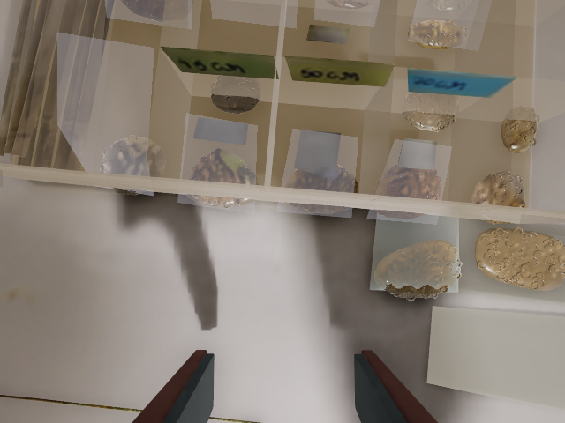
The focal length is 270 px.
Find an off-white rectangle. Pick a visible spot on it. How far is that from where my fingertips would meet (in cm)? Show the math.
Where the fingertips would meet: pixel (284, 375), depth ≈ 10.2 cm
Off-white rectangle: pixel (497, 358), depth ≈ 12.2 cm
Forward = object depth − fingertip depth = 12.2 − 10.2 = 2.0 cm
Right of the fingertips ≈ 9.7 cm
Down from the fingertips ≈ 0.5 cm
Total distance = √(forward² + right² + down²) = √(2.0² + 9.7² + 0.5²) = 9.9 cm
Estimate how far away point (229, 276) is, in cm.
12.6
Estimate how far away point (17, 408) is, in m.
0.122
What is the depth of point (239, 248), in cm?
12.7
